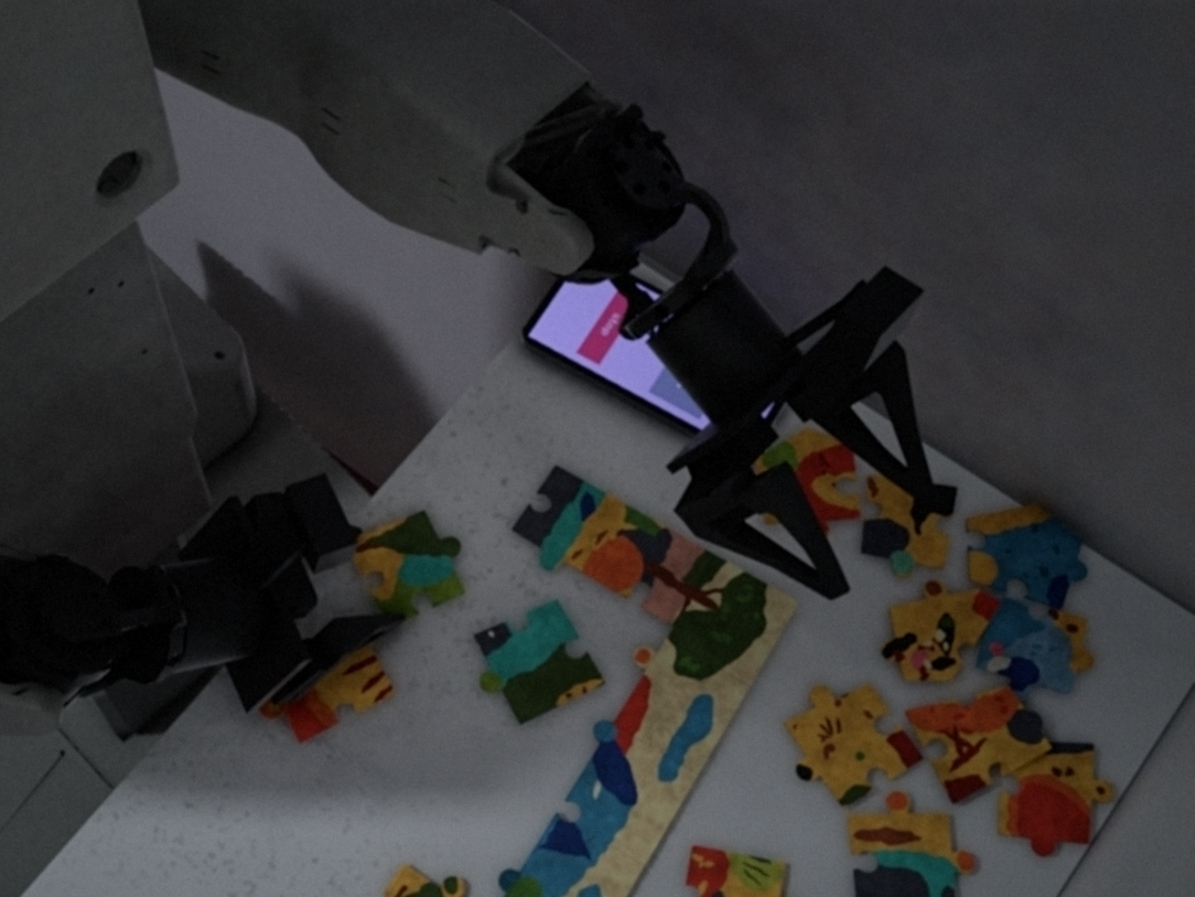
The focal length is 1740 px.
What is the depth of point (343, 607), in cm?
102.3
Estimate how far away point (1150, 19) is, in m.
0.721
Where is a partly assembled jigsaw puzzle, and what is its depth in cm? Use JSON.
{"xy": [659, 562], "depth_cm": 103.5}
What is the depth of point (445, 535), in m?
1.042
